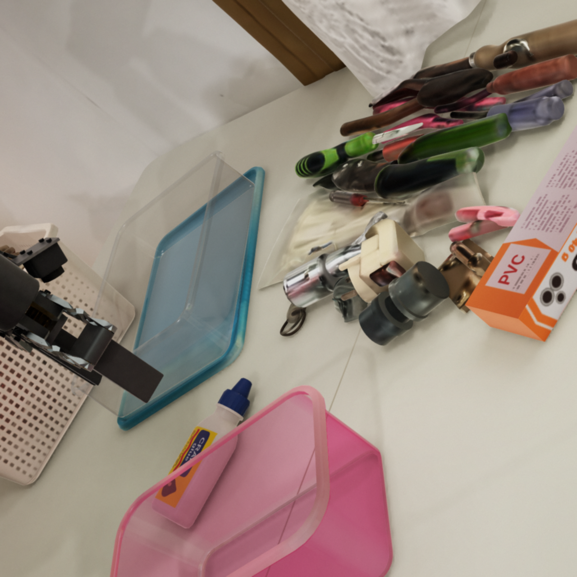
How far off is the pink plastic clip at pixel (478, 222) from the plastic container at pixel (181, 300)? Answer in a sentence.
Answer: My estimate is 39.1 cm.
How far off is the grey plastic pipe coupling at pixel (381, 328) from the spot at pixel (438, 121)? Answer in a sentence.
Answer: My estimate is 21.4 cm.
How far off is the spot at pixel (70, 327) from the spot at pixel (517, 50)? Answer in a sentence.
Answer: My estimate is 52.6 cm.
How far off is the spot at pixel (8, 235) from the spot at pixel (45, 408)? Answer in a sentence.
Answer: My estimate is 23.7 cm.
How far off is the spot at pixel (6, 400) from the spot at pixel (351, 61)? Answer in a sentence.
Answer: My estimate is 46.9 cm.
